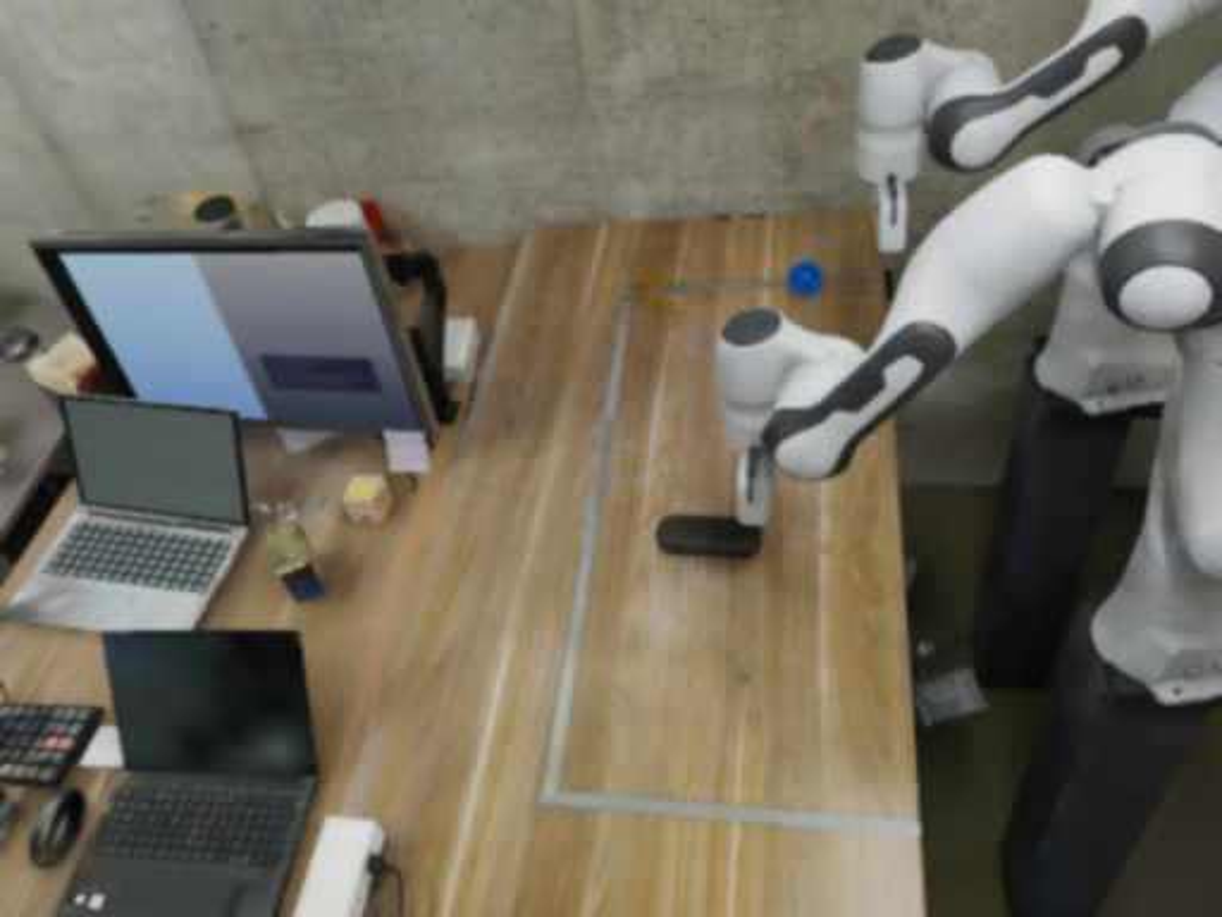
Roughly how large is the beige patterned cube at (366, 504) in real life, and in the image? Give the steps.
Physical span ≈ 8.0 cm
Edge pixels: (366, 475), (366, 522)
Apparent span = 522 − 475 = 47 px
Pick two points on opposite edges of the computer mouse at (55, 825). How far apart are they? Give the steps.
Physical span ≈ 6.5 cm
Edge pixels: (36, 816), (78, 837)
Apparent span = √((78 − 36)² + (837 − 816)²) = 47 px
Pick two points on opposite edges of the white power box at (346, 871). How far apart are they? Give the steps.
Physical span ≈ 7.8 cm
Edge pixels: (310, 861), (371, 878)
Apparent span = √((371 − 310)² + (878 − 861)²) = 63 px
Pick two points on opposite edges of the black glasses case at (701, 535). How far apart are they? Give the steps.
Physical span ≈ 15.9 cm
Edge pixels: (656, 533), (763, 539)
Apparent span = √((763 − 656)² + (539 − 533)²) = 107 px
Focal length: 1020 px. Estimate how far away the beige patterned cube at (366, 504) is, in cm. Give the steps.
Depth = focal length × physical span / apparent span = 1020 × 8.0 / 47 = 173.6 cm
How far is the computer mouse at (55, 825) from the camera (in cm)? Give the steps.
Depth = focal length × physical span / apparent span = 1020 × 6.5 / 47 = 141.1 cm
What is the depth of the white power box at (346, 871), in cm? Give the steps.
Depth = focal length × physical span / apparent span = 1020 × 7.8 / 63 = 126.3 cm
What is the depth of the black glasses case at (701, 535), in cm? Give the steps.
Depth = focal length × physical span / apparent span = 1020 × 15.9 / 107 = 151.6 cm
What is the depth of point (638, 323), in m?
1.929
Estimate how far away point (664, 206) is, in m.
2.135
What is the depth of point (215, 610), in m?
1.666
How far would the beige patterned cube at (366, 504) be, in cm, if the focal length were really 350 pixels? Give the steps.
Depth = focal length × physical span / apparent span = 350 × 8.0 / 47 = 59.6 cm
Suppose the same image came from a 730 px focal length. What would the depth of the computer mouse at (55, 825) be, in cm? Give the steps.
Depth = focal length × physical span / apparent span = 730 × 6.5 / 47 = 101.0 cm
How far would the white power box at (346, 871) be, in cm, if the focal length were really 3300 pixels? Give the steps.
Depth = focal length × physical span / apparent span = 3300 × 7.8 / 63 = 408.6 cm
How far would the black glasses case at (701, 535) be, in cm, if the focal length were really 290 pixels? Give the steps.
Depth = focal length × physical span / apparent span = 290 × 15.9 / 107 = 43.1 cm
